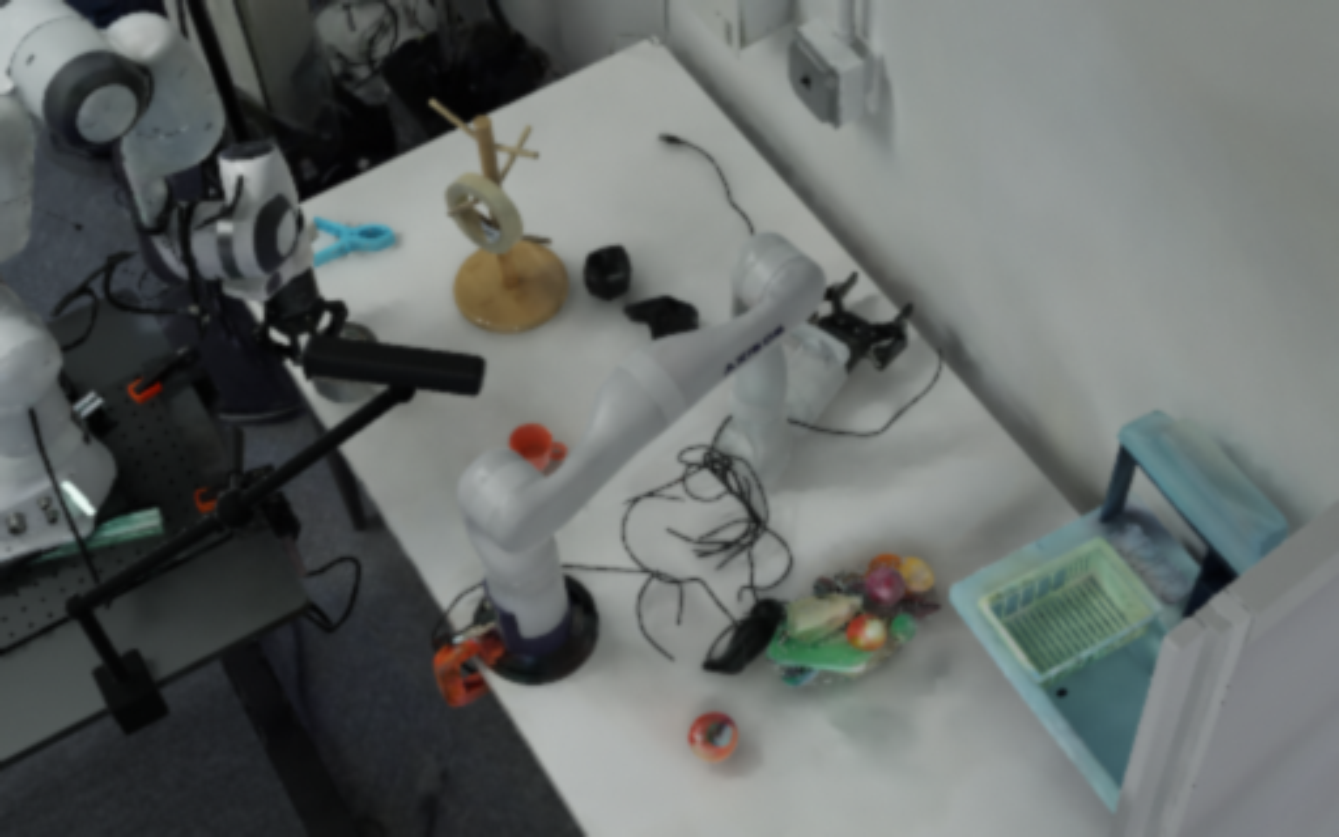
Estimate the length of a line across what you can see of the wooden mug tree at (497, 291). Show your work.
Physical size ≈ 16.5 cm
Edges: (455, 304), (567, 271)
Size in pixels = √((567 - 455)² + (304 - 271)²) = 117 px
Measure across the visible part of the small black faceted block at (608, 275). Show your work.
Physical size ≈ 7.7 cm
Edges: (608, 245), (608, 300)
Size in pixels = 300 - 245 = 55 px
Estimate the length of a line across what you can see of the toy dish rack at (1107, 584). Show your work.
Physical size ≈ 13.0 cm
Edges: (1046, 565), (1100, 659)
Size in pixels = √((1100 - 1046)² + (659 - 565)²) = 108 px
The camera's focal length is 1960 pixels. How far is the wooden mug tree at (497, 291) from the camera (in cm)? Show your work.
Distance = focal length × physical size / size in pixels = 1960 × 16.5 / 117 = 276.4 cm
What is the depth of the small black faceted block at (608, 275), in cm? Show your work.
Distance = focal length × physical size / size in pixels = 1960 × 7.7 / 55 = 274.4 cm
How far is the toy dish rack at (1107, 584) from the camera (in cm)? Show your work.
Distance = focal length × physical size / size in pixels = 1960 × 13.0 / 108 = 235.9 cm
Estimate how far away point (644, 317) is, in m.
2.698
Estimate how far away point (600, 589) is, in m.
2.504
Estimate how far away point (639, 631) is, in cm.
246.7
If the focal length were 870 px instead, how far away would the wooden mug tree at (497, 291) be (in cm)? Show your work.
Distance = focal length × physical size / size in pixels = 870 × 16.5 / 117 = 122.7 cm
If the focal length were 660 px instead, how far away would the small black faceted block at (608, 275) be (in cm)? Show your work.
Distance = focal length × physical size / size in pixels = 660 × 7.7 / 55 = 92.4 cm
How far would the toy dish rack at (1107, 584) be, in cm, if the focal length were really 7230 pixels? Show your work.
Distance = focal length × physical size / size in pixels = 7230 × 13.0 / 108 = 870.3 cm
